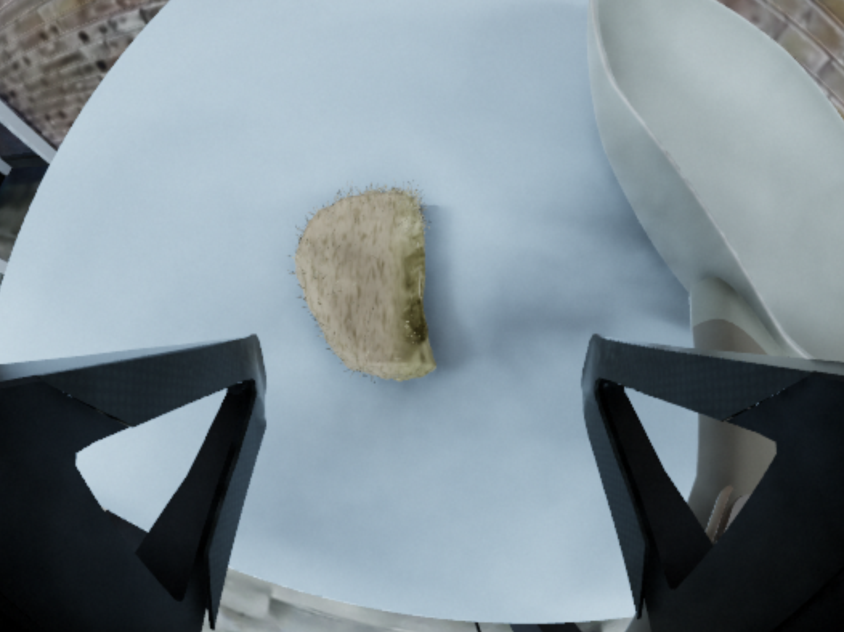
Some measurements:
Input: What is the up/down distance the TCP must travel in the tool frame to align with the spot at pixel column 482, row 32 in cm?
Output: 15.9 centimeters up
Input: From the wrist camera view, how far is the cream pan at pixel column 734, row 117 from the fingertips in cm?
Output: 36.2 centimeters
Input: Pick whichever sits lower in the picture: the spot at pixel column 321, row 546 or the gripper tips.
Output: the spot at pixel column 321, row 546
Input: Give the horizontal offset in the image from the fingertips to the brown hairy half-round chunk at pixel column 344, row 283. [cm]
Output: 3.0 centimeters left
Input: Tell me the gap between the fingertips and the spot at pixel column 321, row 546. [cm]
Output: 13.2 centimeters
